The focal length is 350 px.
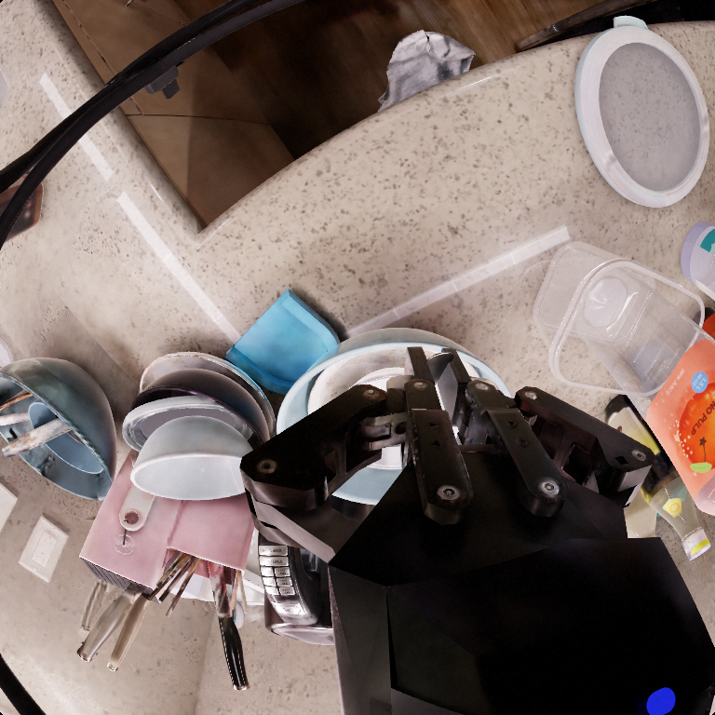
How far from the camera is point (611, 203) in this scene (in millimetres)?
254

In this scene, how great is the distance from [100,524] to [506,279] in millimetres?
528

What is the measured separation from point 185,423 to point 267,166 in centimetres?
57.9

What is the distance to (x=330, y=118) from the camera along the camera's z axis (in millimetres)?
900

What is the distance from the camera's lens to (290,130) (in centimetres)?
92.2

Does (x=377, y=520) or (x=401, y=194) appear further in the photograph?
(x=401, y=194)

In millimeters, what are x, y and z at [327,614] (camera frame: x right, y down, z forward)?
(-30, 252, 275)

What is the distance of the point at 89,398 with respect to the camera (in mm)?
353

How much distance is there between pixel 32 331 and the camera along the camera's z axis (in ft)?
1.170

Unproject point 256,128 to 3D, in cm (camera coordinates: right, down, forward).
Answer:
(-24.5, -55.5, 69.2)

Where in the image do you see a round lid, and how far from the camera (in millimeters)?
(641, 134), 196 millimeters

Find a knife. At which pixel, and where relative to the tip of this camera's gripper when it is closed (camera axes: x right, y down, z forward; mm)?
(107, 619), offset (-302, 275, 55)

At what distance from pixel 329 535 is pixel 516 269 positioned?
1.007 feet

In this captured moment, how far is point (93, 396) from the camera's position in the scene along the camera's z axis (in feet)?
1.198

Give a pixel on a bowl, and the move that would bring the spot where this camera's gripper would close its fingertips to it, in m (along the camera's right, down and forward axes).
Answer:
(200, 470), offset (-0.231, 0.137, 0.217)

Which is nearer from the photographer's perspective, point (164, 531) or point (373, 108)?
point (164, 531)

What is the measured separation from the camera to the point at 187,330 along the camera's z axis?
0.354 m

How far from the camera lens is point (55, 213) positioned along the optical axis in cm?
26.4

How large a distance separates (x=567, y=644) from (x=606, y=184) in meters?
0.365

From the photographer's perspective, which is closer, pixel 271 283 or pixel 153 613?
pixel 271 283
